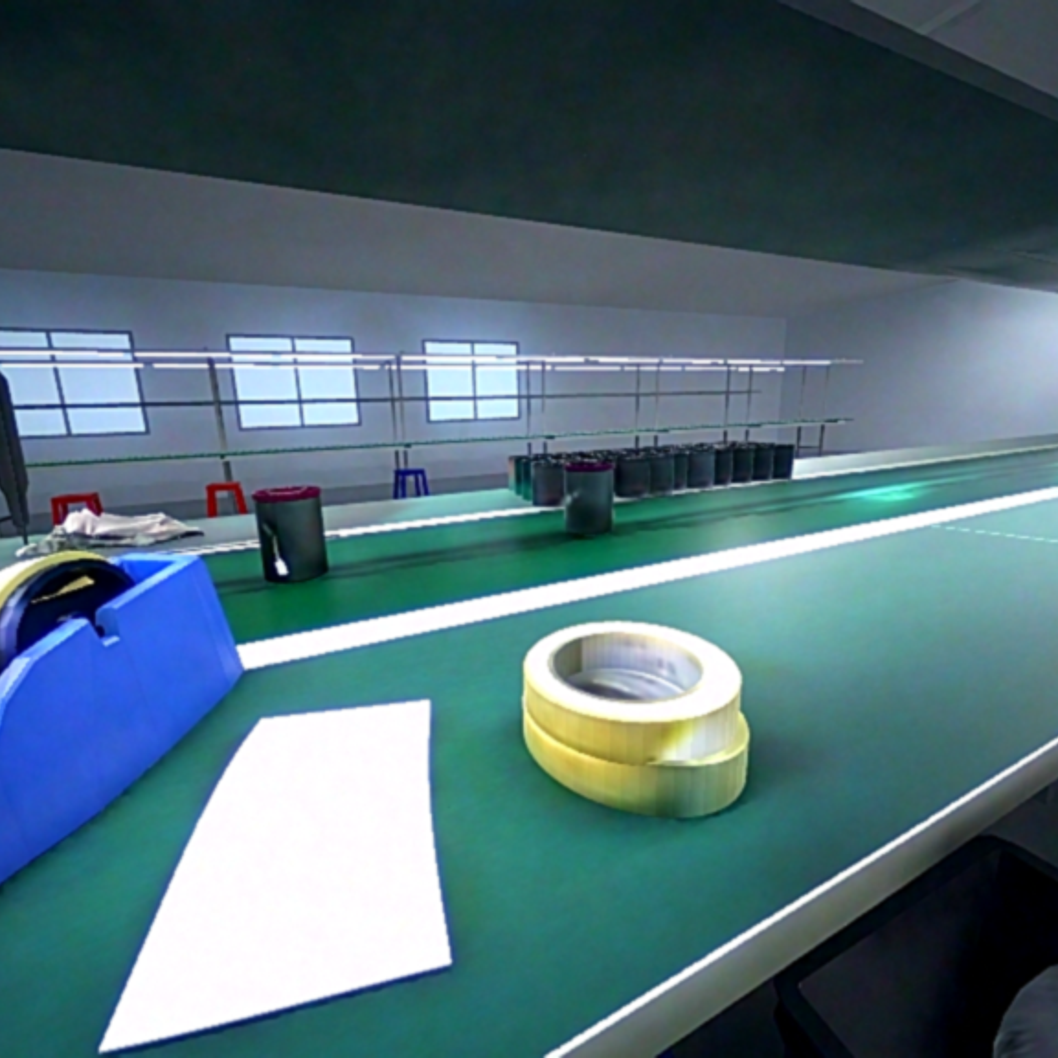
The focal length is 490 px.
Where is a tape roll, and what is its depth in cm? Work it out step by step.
Pixel: (665, 737)
Endpoints: (525, 694), (739, 694)
Size in the image = 739 - 525 = 214 px
Real size ~ 9.4 cm
Depth = focal length * real size / size in the image = 490 * 9.4 / 214 = 21.5 cm
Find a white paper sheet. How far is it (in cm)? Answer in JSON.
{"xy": [320, 900], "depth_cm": 17.5}
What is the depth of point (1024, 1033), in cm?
45.5
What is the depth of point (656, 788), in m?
0.203
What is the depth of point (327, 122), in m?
0.574
